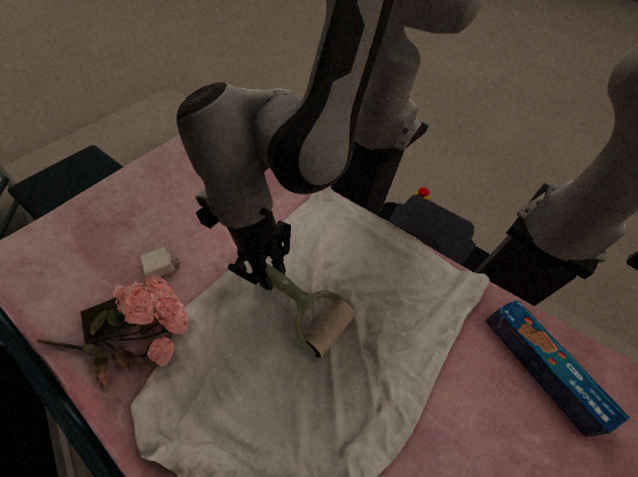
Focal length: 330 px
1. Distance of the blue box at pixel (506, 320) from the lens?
613 mm.
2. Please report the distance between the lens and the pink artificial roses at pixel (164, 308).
497 mm.
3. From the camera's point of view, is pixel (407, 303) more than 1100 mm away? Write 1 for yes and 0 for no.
0
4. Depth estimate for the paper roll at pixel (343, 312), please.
582 mm.
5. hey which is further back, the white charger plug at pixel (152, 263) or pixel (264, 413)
The white charger plug at pixel (152, 263).
